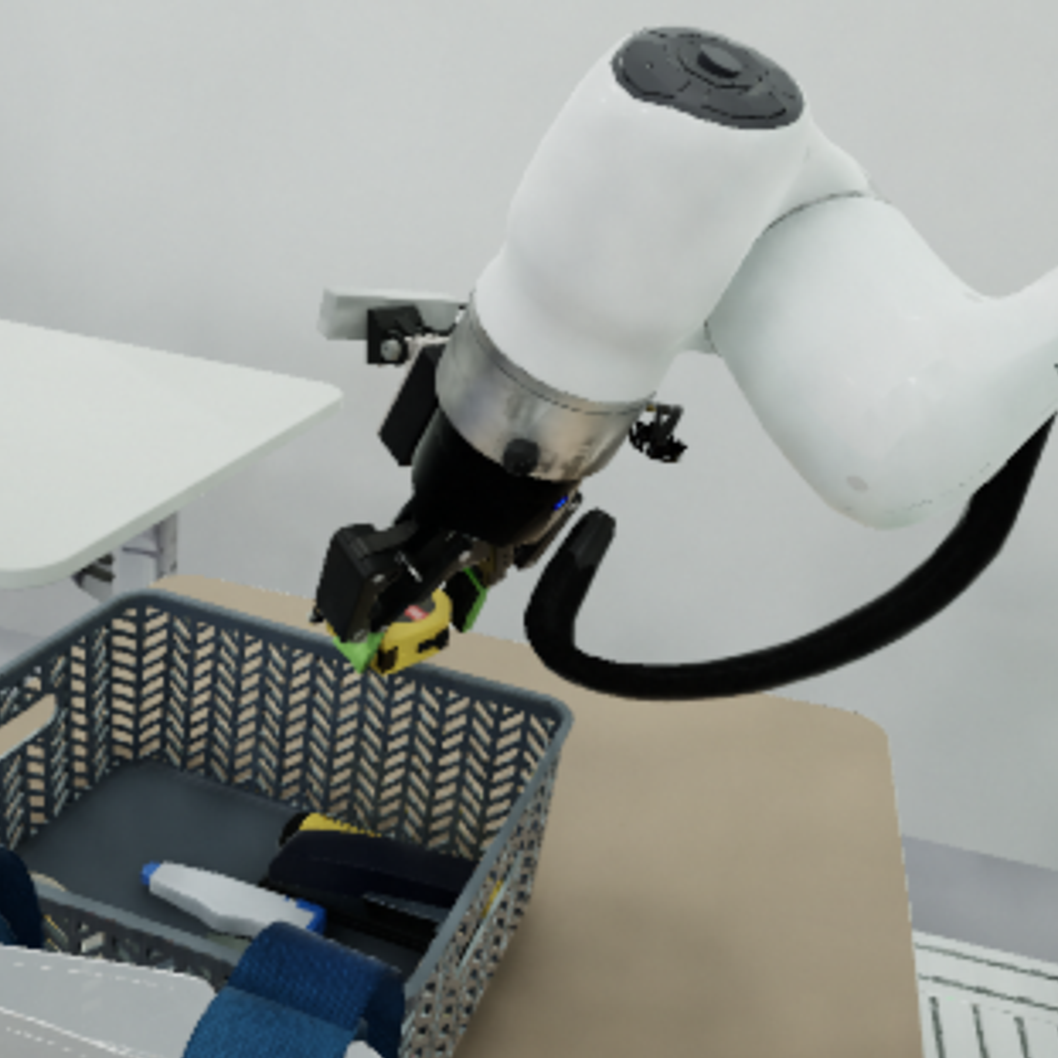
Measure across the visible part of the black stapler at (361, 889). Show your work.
Physical size ≈ 5.0 cm
Opposite edges: (348, 928), (380, 837)
Size in pixels = √((380 - 348)² + (928 - 837)²) = 96 px
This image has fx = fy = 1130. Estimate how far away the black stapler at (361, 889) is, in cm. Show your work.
Distance from the camera = focal length · physical size / size in pixels = 1130 · 5.0 / 96 = 58.9 cm
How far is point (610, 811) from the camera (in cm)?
74.1
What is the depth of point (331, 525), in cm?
217.9
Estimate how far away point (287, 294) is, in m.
2.063
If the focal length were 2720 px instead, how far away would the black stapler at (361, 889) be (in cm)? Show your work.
Distance from the camera = focal length · physical size / size in pixels = 2720 · 5.0 / 96 = 141.7 cm
